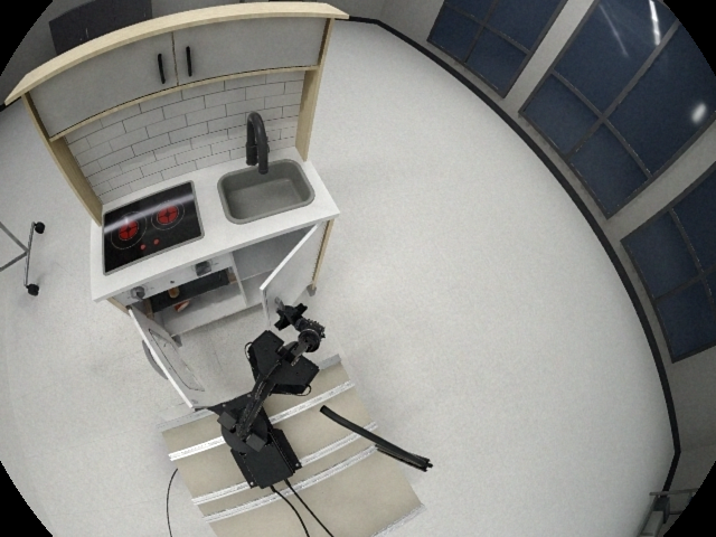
> Estimate how far from the lens pixel (276, 370) is.
(1) 0.642 m
(2) 0.193 m
(3) 0.352 m
(4) 0.106 m
3
> Would you say the white cabinet door at (282, 280) or pixel (380, 288) is farther from the camera?
(1) the white cabinet door at (282, 280)
(2) pixel (380, 288)
2
> How far away does the white oven door at (171, 368) sit from the point where this was shot?
(1) 0.562 m
(2) 0.911 m
1
> Given pixel (99, 156) and pixel (561, 449), return the one farther from the camera.
(1) pixel (99, 156)
(2) pixel (561, 449)
2
> Could you estimate how far pixel (512, 228) is from the camera?
(1) 1.765 m
(2) 3.392 m
(3) 6.515 m
(4) 0.919 m
1
> How far into the scene is pixel (356, 188), counting from the camera?
(1) 1.539 m
(2) 0.808 m
1
